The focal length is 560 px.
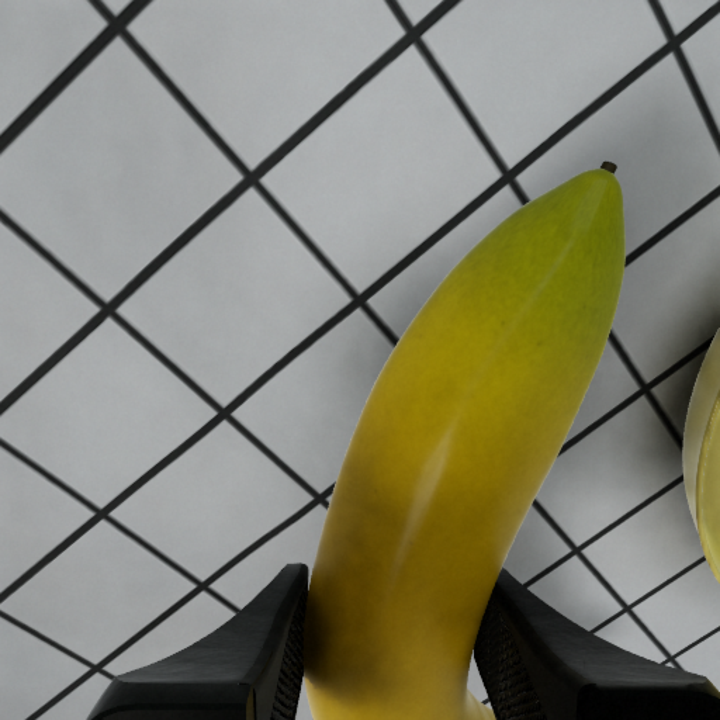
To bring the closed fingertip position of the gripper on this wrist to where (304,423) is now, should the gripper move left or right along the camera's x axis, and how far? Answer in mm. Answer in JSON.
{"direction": "left", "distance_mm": 24}

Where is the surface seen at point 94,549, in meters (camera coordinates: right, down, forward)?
(-0.078, 0.056, 0.165)

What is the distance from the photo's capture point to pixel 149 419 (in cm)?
15.1

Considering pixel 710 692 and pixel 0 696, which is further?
pixel 0 696

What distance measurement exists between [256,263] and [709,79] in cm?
11.9

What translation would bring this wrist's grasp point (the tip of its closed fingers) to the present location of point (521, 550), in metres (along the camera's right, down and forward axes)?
(0.046, 0.001, 0.041)

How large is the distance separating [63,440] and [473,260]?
0.12 meters

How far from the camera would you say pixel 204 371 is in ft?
0.48

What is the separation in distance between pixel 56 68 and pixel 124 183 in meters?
0.03

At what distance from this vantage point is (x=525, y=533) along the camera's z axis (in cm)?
18.6

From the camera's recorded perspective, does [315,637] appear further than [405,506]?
Yes

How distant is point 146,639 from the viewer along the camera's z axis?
182 mm

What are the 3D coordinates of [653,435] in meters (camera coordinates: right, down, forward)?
(0.093, 0.024, 0.177)

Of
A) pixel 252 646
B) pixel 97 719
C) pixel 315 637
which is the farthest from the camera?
pixel 315 637

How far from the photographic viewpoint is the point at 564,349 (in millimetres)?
94

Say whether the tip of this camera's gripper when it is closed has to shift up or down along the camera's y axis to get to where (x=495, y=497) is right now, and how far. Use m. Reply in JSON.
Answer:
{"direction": "up", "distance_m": 0.038}

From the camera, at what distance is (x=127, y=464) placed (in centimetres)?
15.6

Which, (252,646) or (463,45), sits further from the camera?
(463,45)

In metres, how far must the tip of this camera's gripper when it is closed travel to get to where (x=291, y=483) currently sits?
0.04

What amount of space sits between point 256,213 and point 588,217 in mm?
76

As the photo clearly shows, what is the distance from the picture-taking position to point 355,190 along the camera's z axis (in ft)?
0.44

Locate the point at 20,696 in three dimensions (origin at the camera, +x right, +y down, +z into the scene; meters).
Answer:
(-0.112, 0.111, 0.184)

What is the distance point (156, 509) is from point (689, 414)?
159mm

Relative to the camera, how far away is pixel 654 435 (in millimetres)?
177

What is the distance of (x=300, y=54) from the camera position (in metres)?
0.12

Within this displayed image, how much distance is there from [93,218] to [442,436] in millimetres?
94

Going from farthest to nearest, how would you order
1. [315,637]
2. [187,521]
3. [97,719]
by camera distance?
[187,521] > [315,637] > [97,719]
